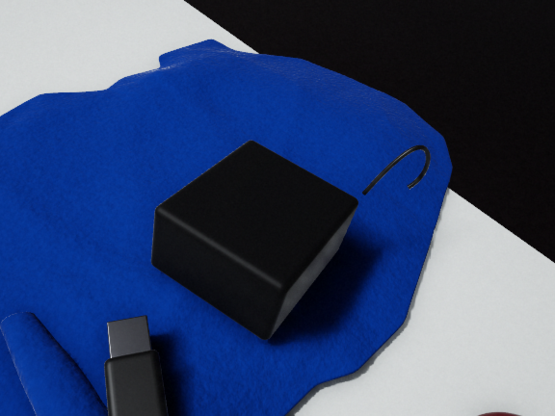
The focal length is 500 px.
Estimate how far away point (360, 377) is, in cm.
18.4
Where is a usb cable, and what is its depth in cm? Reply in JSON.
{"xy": [140, 374], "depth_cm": 14.4}
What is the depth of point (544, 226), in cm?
143.3
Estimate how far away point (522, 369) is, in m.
0.20
